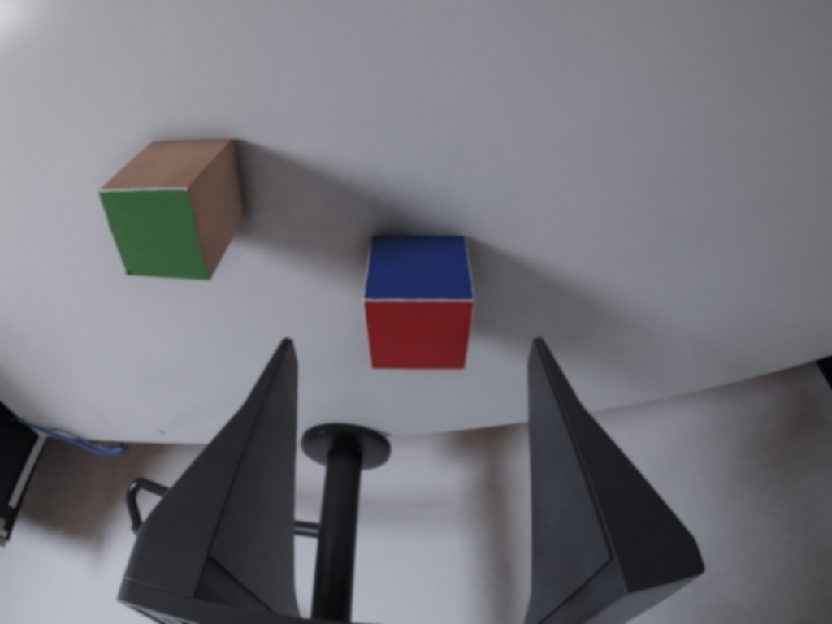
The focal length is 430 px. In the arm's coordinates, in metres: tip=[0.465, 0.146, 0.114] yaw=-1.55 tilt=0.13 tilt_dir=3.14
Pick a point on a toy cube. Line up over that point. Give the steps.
Toy cube: pixel (420, 288)
Spot straight below the gripper: (414, 226)
Gap right in the picture ≈ 0.002 m
Gap up in the picture ≈ -0.003 m
Picture right, in the arm's axes = (cos(yaw), sin(yaw)) = (cos(-1.55), sin(-1.55)) = (0.021, -1.000)
Picture up, in the arm's axes = (-sin(yaw), cos(yaw)) = (1.000, 0.021)
Move = gap right × picture right + gap up × picture up = 0.002 × (0.021, -1.000) + (-0.003) × (1.000, 0.021) = (-0.003, -0.002) m
Target = tip + move = (0.465, 0.146) + (-0.003, -0.002) = (0.462, 0.144) m
Length of the move = √((-0.003)² + (-0.002)²) = 0.004 m
Already lined up (within 0.02 m)? 0.004 < 0.02, so yes
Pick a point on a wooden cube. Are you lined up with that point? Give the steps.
Wooden cube: pixel (173, 236)
Spot straight below the gripper: (414, 226)
Gap right in the picture ≈ -0.082 m
Gap up in the picture ≈ 0.027 m, ignoring height (the point only appears below the landing spot because of the viewpoint)
Picture right, in the arm's axes = (cos(yaw), sin(yaw)) = (cos(-1.55), sin(-1.55)) = (0.021, -1.000)
Picture up, in the arm's axes = (-sin(yaw), cos(yaw)) = (1.000, 0.021)
Move = gap right × picture right + gap up × picture up = -0.082 × (0.021, -1.000) + 0.027 × (1.000, 0.021) = (0.025, 0.083) m
Target = tip + move = (0.465, 0.146) + (0.025, 0.083) = (0.490, 0.229) m
Length of the move = √(0.025² + 0.083²) = 0.087 m
Lined up (within 0.02 m)? 0.087 ≥ 0.02, so no
